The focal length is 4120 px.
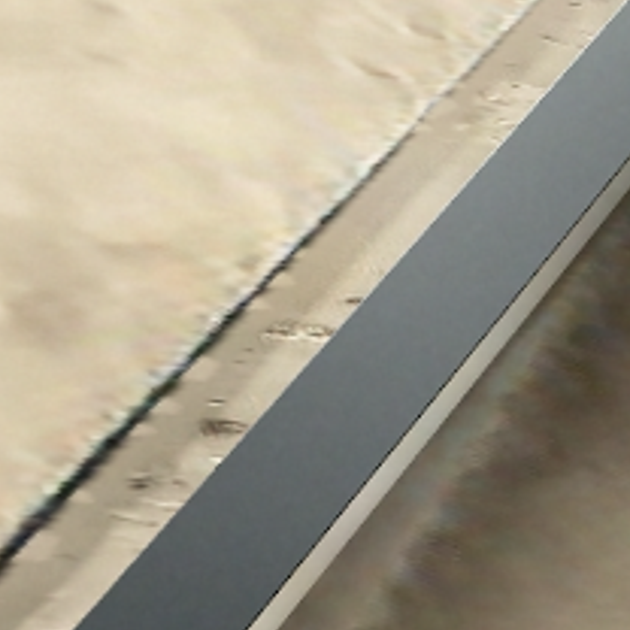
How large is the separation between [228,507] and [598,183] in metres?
0.174

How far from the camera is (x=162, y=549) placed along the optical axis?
0.782 meters

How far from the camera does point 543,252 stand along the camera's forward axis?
90.7 cm

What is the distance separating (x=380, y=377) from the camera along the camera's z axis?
2.788ft

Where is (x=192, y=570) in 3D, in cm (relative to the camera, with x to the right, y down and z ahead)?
(-2.3, 4.8, 78.0)

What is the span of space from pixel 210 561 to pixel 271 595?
13mm

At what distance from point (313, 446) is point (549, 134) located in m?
0.150

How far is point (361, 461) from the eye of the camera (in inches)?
32.50

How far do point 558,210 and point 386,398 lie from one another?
0.317 feet

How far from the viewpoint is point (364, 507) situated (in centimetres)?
84.2

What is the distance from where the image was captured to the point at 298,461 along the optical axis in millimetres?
818

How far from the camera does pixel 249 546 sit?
79.2cm

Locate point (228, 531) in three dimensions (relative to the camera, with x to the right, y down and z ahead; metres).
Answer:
(-0.017, 0.042, 0.793)

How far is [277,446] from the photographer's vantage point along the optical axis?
0.819 metres

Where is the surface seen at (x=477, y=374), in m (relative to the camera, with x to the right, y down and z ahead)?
(0.035, 0.013, 0.901)

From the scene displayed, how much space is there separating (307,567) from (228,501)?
0.021 m

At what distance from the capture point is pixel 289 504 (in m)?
0.806

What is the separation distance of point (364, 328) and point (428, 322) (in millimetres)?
17
